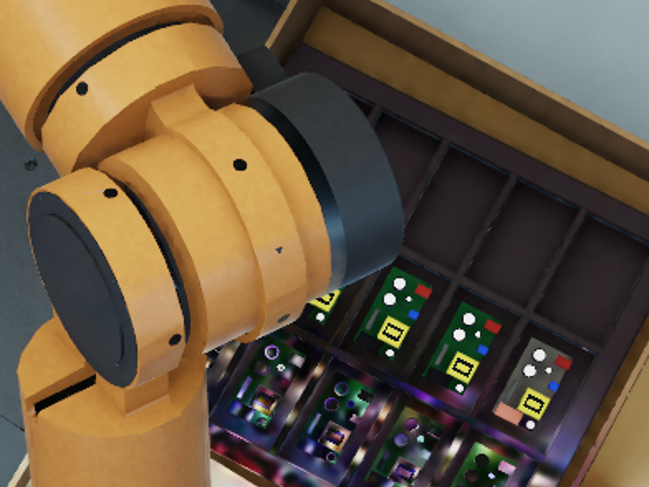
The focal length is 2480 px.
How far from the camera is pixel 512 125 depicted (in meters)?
2.192

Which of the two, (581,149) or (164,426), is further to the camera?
(581,149)

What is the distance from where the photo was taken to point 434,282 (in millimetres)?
2154

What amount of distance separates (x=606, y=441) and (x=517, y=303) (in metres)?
0.152

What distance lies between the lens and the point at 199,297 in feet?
4.390

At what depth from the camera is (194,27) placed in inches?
55.04

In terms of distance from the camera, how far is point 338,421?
2129 mm

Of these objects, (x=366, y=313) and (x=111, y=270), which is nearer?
(x=111, y=270)

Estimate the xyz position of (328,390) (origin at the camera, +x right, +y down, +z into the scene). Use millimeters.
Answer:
(4, 126, 2136)

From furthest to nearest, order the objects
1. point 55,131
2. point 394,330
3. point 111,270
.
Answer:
point 394,330 > point 55,131 > point 111,270

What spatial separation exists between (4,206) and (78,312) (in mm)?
964

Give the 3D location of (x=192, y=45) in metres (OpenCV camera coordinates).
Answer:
(-0.074, -0.111, 1.387)

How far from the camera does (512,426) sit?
6.958 ft

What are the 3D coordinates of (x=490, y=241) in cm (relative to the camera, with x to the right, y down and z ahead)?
(14.5, -0.2, 215.8)

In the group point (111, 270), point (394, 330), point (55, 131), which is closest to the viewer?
point (111, 270)

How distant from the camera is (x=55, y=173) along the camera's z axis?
7.627 feet

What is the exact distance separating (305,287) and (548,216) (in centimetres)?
82.1

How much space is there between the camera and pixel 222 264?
1.334 m

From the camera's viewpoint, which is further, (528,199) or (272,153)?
(528,199)

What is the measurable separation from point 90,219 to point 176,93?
0.349ft

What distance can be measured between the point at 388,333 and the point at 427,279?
0.065m

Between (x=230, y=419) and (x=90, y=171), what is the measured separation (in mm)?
812

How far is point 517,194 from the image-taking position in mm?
2165
